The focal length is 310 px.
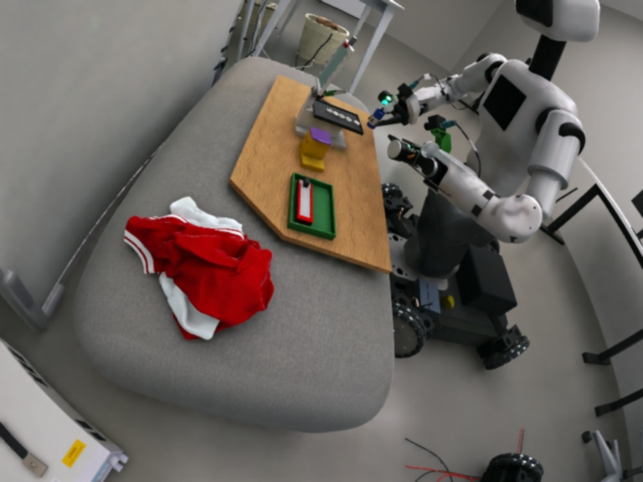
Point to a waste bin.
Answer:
(312,150)

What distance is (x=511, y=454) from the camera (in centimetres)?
71.2

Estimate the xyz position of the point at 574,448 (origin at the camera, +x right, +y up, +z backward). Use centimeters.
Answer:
(133.6, -109.3, -101.4)

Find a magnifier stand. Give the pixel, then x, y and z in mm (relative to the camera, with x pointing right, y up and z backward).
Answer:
[308,112], at (-30, 293, -676)

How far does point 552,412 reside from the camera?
1.09m

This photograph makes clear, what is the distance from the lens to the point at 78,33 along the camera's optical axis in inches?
12.57

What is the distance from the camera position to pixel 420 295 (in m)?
0.91

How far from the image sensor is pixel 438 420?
856mm

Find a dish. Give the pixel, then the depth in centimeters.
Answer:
(320, 212), 57.2 centimeters

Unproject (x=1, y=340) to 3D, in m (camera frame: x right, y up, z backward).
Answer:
(-0.600, -0.187, -0.347)

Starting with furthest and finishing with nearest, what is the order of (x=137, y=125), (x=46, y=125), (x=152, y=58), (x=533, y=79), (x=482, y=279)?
(x=482, y=279)
(x=137, y=125)
(x=152, y=58)
(x=533, y=79)
(x=46, y=125)

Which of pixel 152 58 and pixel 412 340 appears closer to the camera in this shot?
pixel 152 58

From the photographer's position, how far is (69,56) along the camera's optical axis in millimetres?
331

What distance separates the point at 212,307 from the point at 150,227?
5.52 inches

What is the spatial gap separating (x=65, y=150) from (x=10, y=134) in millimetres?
174

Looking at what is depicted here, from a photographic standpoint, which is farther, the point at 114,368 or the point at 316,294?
the point at 316,294

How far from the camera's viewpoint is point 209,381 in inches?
15.31

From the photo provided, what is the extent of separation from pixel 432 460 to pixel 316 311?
2.338 feet

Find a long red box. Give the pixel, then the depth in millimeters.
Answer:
[296,219], 518 millimeters

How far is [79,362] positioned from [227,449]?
397mm

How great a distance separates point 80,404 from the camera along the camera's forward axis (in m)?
0.49
